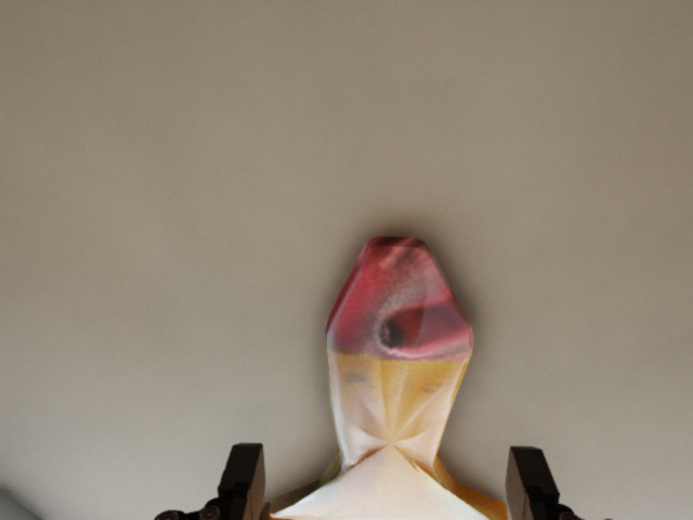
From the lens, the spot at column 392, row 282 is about 13.9cm away.
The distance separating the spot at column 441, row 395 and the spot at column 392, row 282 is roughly 4.7cm.
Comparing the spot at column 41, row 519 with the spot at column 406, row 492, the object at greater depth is the spot at column 41, row 519.
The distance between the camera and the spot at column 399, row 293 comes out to 14.1cm.
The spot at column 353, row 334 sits 15.4cm from the camera.
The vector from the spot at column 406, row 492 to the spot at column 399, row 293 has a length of 9.8cm.
